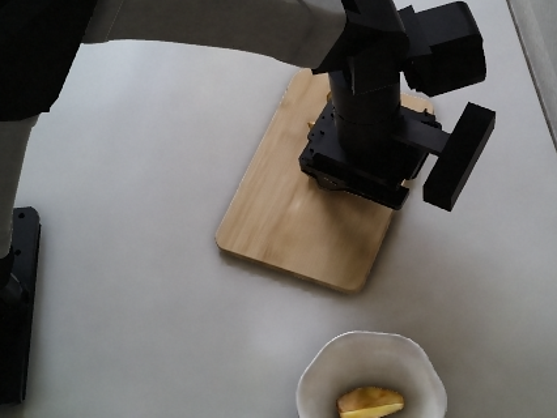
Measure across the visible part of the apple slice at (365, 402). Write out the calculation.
Real span ~ 5.8 cm
Edge pixels: (336, 402), (404, 402)
Span in the image = 404 - 336 = 68 px
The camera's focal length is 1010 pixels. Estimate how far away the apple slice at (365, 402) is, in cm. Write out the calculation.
Depth = focal length * real span / span in the image = 1010 * 5.8 / 68 = 86.1 cm
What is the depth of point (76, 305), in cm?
96.1
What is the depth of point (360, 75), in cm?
73.6
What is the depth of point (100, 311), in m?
0.955
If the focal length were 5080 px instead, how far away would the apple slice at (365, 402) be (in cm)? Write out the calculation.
Depth = focal length * real span / span in the image = 5080 * 5.8 / 68 = 433.3 cm
